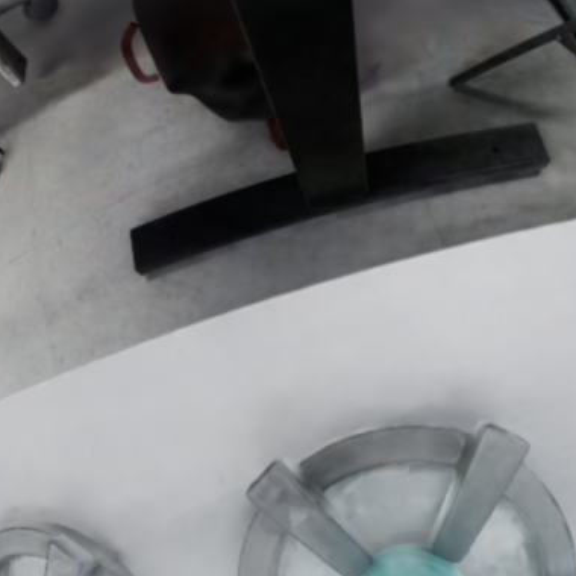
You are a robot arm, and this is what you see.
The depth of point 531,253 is 7 inches.
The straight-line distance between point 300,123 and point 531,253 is 13 inches.
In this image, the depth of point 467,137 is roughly 25 inches.
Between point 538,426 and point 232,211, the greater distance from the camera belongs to point 232,211.
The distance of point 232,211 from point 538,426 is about 22 inches.
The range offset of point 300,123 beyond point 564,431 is 12 inches.
